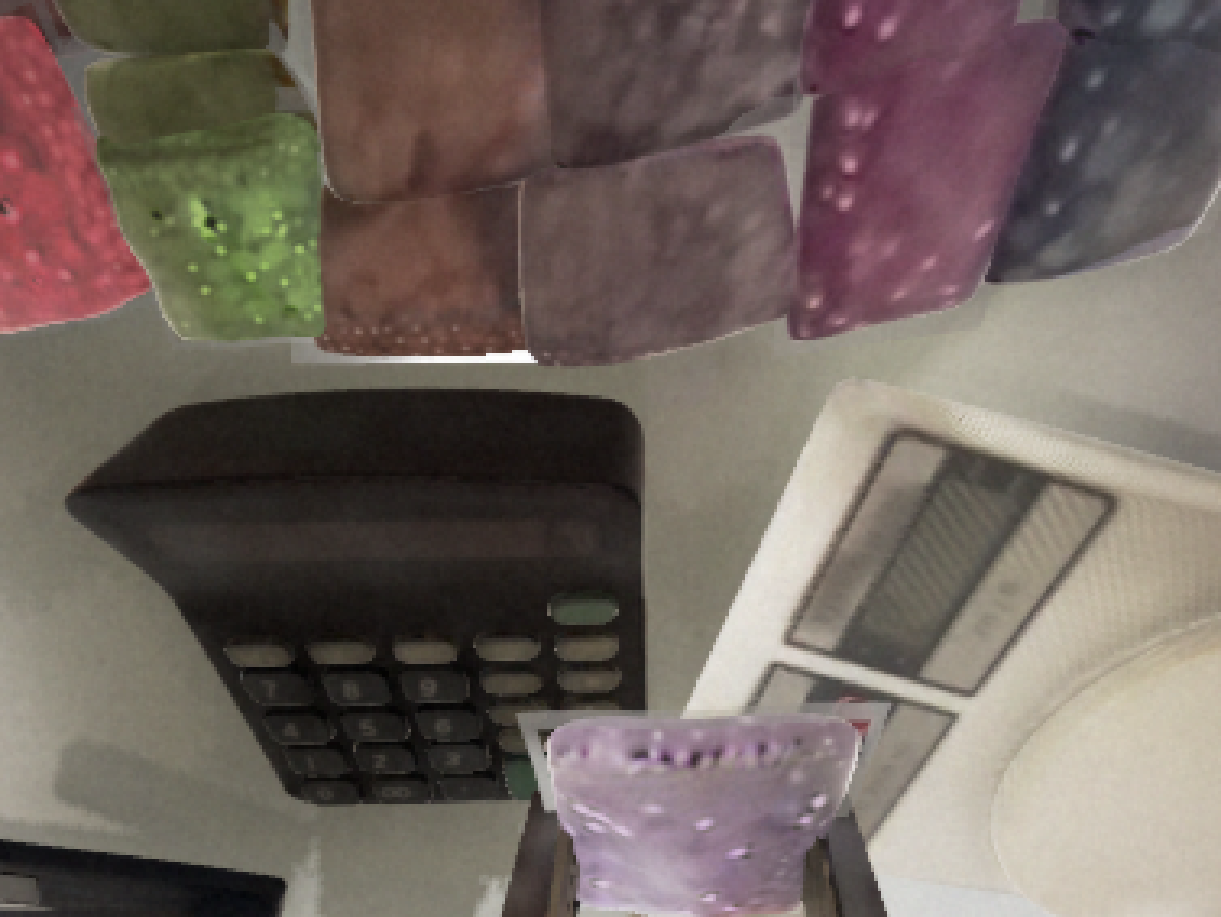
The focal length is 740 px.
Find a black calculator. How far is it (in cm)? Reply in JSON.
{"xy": [435, 607], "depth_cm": 18.5}
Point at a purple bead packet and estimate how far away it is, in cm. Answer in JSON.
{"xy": [642, 782], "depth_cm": 9.5}
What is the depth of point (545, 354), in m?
0.155
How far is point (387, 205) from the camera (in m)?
0.139
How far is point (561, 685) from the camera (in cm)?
20.2
